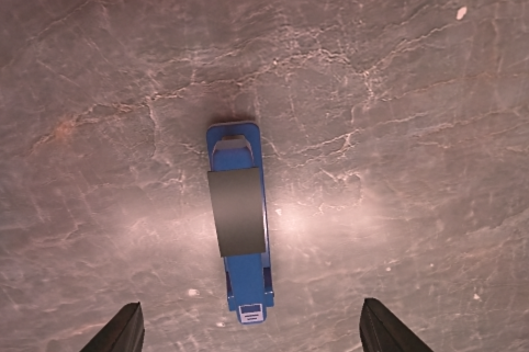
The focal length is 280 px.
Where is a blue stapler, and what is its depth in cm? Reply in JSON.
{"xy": [240, 233], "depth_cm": 16.3}
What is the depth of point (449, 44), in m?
0.190
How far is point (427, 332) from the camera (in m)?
0.272
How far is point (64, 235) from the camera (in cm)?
21.8
